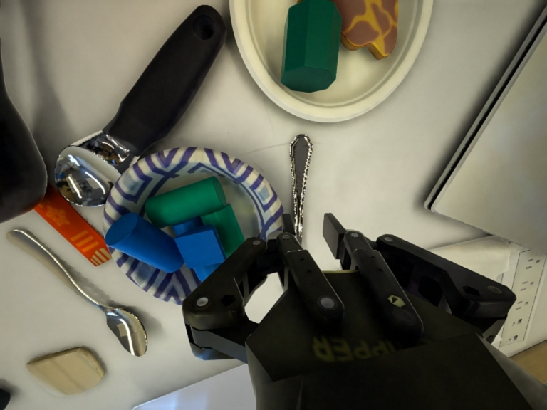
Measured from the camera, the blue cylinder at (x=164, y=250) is 16.9 cm away.
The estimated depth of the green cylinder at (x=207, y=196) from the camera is 16.4 cm.
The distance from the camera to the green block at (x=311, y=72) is 13.7 cm.
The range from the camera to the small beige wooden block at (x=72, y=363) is 24.0 cm.
